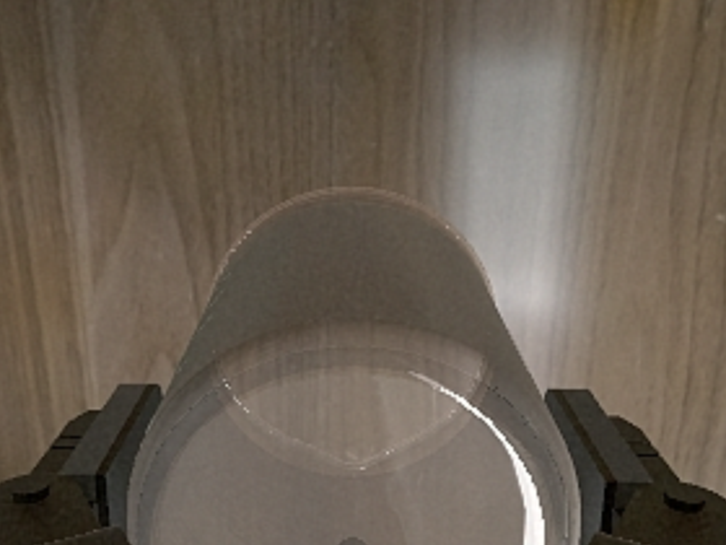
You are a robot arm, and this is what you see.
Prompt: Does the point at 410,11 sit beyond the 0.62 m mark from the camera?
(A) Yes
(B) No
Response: (B) No

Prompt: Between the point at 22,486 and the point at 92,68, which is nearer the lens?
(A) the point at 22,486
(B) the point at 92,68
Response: (A) the point at 22,486

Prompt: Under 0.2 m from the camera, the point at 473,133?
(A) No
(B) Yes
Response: (A) No

